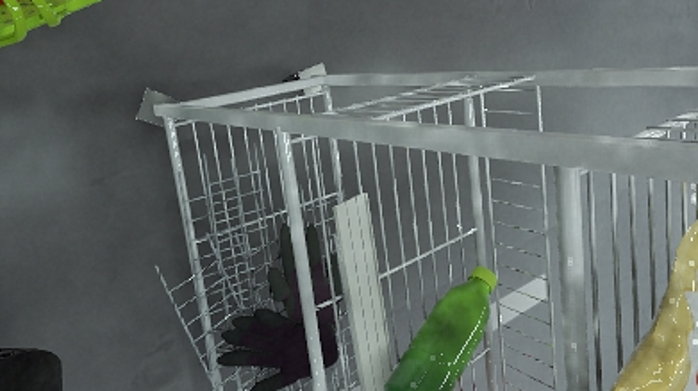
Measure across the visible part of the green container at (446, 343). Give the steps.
True size ≈ 5.8 cm
Endpoints: (419, 328), (471, 357)
Size in pixels = √((471 − 419)² + (357 − 328)²) = 60 px
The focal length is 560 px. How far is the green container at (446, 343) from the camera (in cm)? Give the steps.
Distance from the camera = focal length × true size / size in pixels = 560 × 5.8 / 60 = 54.1 cm
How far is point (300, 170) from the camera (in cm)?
95.0
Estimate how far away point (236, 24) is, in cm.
85.8
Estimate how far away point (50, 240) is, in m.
0.73
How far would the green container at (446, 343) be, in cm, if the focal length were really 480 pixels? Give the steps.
Distance from the camera = focal length × true size / size in pixels = 480 × 5.8 / 60 = 46.4 cm
